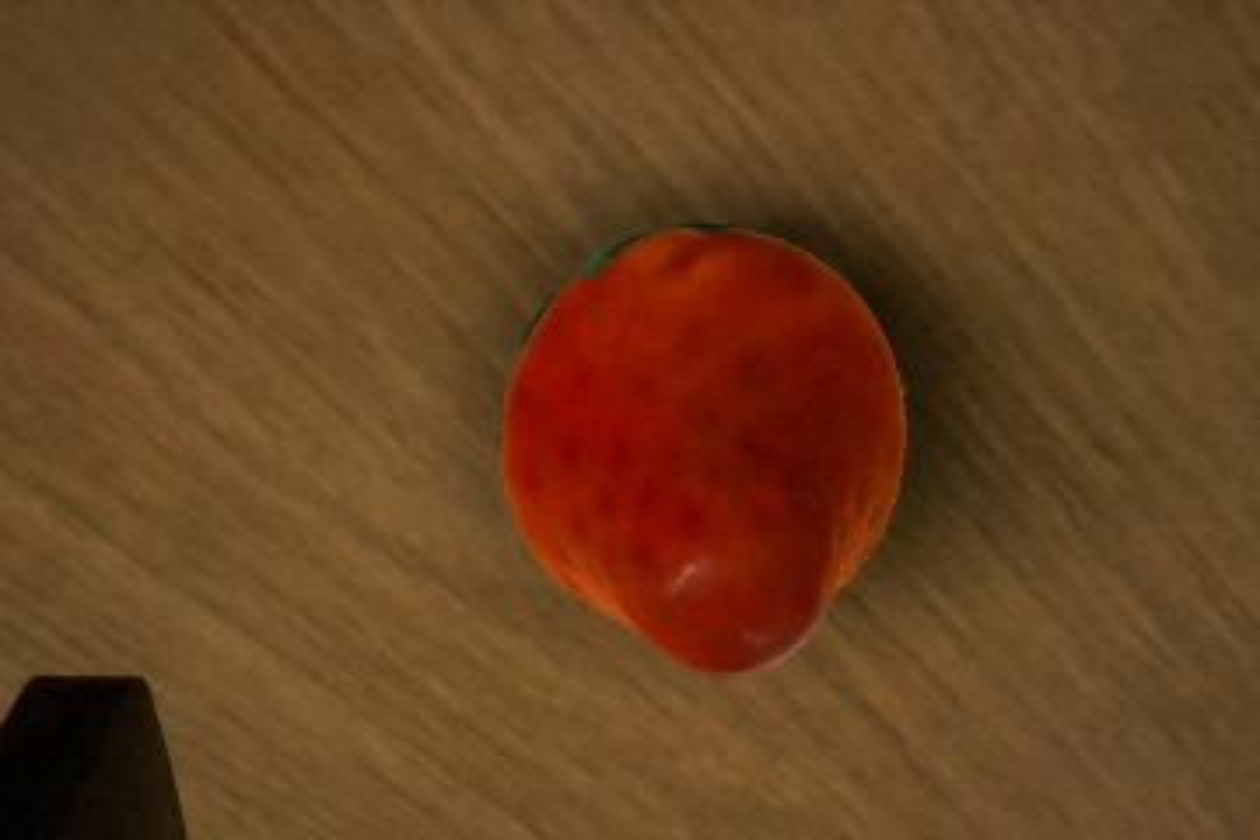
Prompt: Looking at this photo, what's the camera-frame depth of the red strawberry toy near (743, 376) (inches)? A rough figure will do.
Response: 5 inches

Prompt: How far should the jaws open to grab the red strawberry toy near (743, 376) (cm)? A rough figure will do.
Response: 4 centimeters

